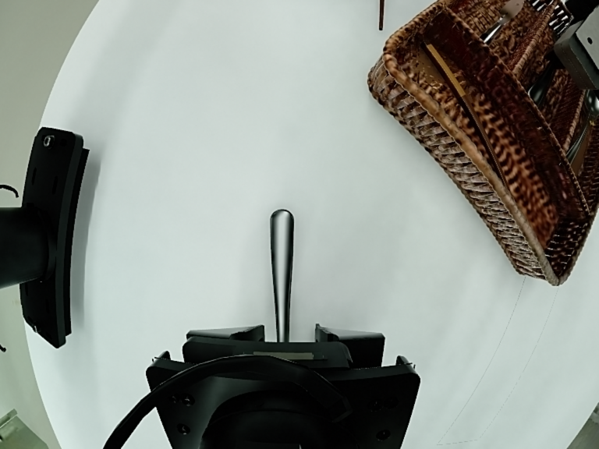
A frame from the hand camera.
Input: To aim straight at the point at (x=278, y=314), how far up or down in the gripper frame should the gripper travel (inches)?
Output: 0.5 up
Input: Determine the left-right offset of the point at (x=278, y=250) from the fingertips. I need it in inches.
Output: 0.3 left
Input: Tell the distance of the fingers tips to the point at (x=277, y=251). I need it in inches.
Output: 2.4
